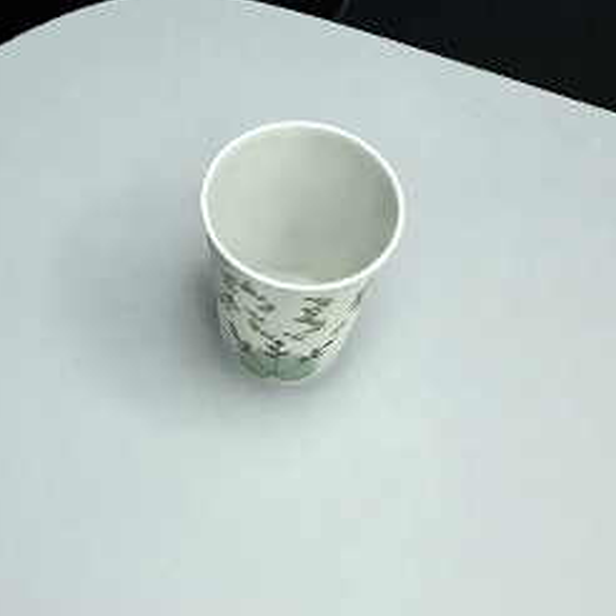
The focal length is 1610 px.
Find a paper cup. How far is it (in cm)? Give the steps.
Pixel: (286, 296)
Opposite edges: (200, 200), (367, 291)
Size in pixels = sqrt((367 - 200)**2 + (291 - 200)**2) = 190 px
True size ~ 8.1 cm
Depth = focal length * true size / size in pixels = 1610 * 8.1 / 190 = 68.6 cm
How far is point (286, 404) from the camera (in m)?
0.752
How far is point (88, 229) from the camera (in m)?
0.798
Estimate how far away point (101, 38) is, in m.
0.872
